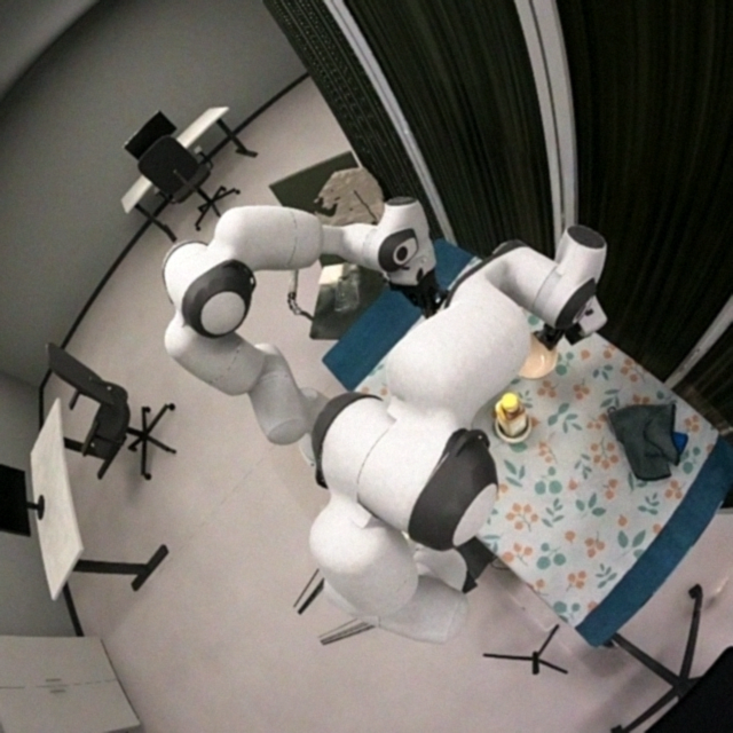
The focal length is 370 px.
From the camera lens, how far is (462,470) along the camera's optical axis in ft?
0.944

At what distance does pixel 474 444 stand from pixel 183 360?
0.470 metres

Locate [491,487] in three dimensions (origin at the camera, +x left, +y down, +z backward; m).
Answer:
(-0.111, 0.107, -0.298)

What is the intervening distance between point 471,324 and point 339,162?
1279 millimetres

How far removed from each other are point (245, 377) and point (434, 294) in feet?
1.656

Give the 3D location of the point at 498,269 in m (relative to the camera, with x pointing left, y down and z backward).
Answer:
(-0.198, -0.145, -0.511)

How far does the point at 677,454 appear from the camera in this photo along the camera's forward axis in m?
0.641

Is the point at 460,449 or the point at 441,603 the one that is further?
the point at 441,603

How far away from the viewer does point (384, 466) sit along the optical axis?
12.44 inches

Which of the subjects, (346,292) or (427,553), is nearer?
(427,553)

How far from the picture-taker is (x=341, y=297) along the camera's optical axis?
167.2cm

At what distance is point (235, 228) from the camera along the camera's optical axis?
0.485m

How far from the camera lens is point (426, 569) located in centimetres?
59.3

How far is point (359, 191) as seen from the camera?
1.408 meters

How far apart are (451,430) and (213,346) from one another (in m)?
0.421

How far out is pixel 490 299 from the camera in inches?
15.16

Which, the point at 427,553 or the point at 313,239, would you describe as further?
the point at 427,553

